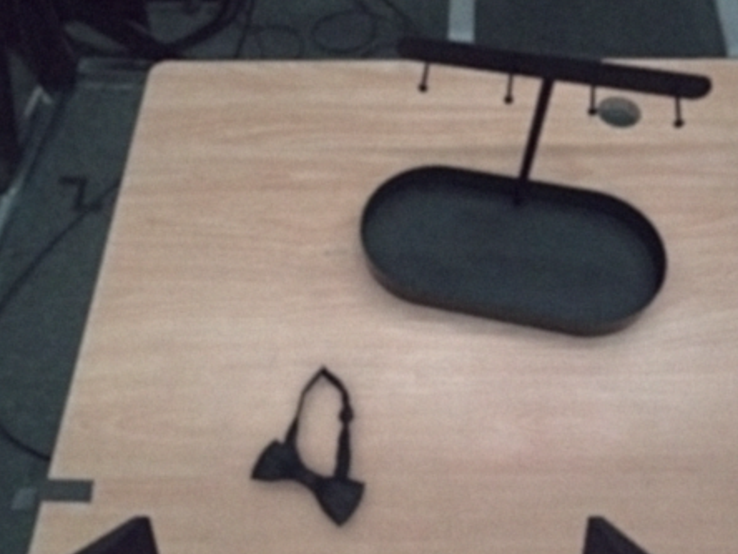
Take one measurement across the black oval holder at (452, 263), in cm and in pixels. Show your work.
True size ≈ 22.9 cm
Opposite edges: (502, 322), (556, 54)
Apparent size = √((556 - 502)² + (322 - 54)²) = 273 px
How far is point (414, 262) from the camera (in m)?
0.630
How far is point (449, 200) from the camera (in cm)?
66.5
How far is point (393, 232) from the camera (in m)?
0.646
